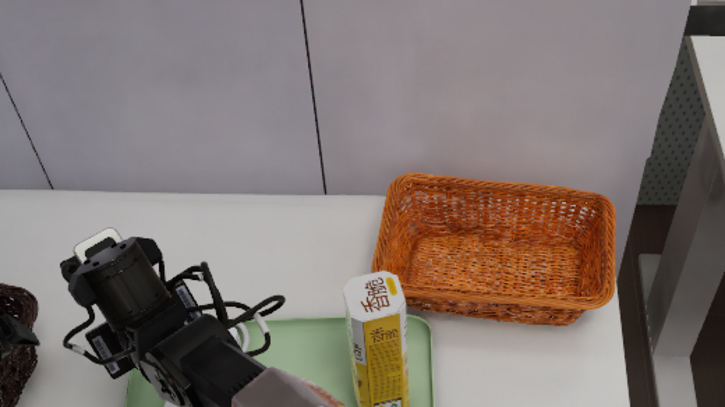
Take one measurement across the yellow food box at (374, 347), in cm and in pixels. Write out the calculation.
Actual span ≈ 6.2 cm
Opposite edges: (350, 350), (406, 344)
Span in the image = √((406 - 350)² + (350 - 344)²) = 56 px
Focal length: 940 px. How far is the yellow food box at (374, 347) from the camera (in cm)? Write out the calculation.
Distance = focal length × actual span / span in the image = 940 × 6.2 / 56 = 104.1 cm
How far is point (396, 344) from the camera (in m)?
1.002
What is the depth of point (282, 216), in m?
1.333
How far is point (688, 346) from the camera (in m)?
1.991
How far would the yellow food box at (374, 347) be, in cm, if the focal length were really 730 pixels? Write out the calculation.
Distance = focal length × actual span / span in the image = 730 × 6.2 / 56 = 80.8 cm
